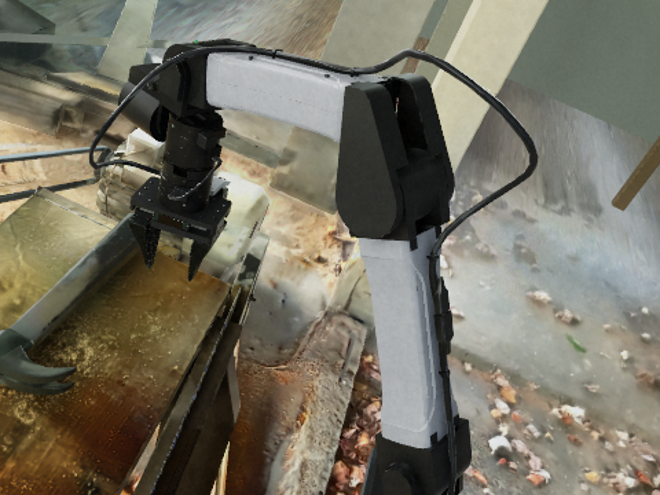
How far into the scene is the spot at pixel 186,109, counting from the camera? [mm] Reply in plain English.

The range from the camera to the spot at pixel 186,109 is 753 mm.

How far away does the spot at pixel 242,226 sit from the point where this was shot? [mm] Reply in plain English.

The photo places the spot at pixel 242,226 at a depth of 2040 mm.

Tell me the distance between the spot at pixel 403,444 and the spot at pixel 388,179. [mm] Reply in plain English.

Taking depth into account, the spot at pixel 403,444 and the spot at pixel 388,179 are 251 mm apart.

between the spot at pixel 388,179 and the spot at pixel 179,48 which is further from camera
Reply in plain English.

Of the spot at pixel 388,179 and the spot at pixel 179,48, the one sitting further away is the spot at pixel 179,48.

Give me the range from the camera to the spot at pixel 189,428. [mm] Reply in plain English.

The estimated depth of the spot at pixel 189,428 from the camera is 809 mm.

